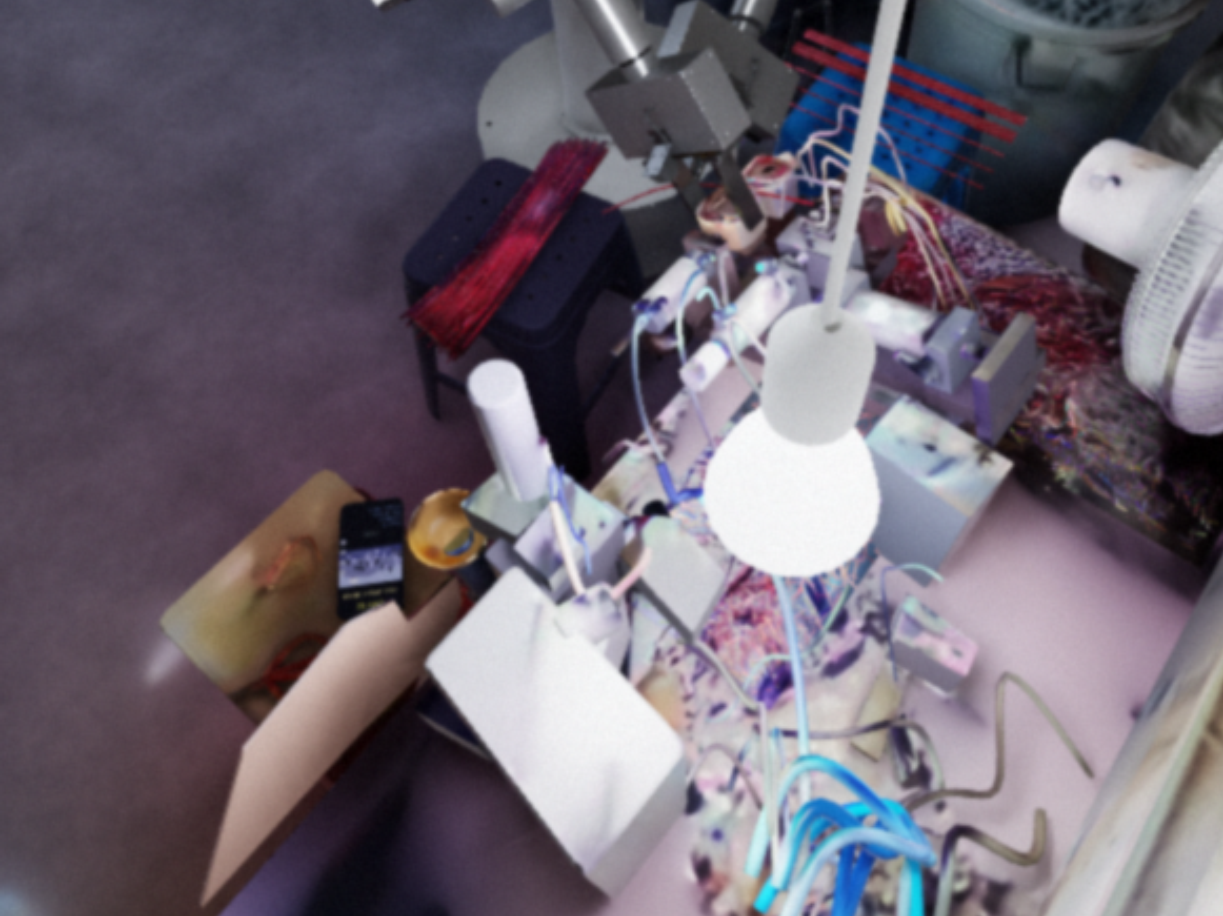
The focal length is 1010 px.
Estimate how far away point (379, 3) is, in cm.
111.1
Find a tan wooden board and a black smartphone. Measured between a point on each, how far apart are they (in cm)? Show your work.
Tan wooden board: at (228, 613), depth ≈ 127.9 cm
Black smartphone: at (369, 565), depth ≈ 129.7 cm
Gap in the image plane ≈ 18.2 cm
Depth gap = 129.7 − 127.9 = 1.8 cm
Total distance = √(gap in the image plane² + depth gap²) = √(18.2² + 1.8²) = 18.3 cm
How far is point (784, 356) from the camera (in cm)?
36.2
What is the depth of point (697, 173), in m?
1.15
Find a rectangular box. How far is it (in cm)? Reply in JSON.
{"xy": [531, 624], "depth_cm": 70.6}
